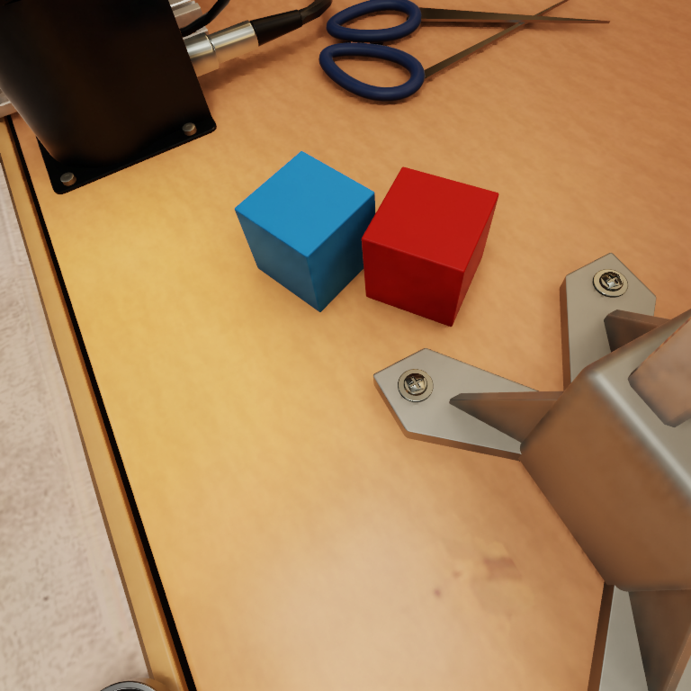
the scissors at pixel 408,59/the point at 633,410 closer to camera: the point at 633,410
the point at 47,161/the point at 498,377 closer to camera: the point at 498,377
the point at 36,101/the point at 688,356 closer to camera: the point at 688,356
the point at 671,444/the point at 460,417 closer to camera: the point at 671,444
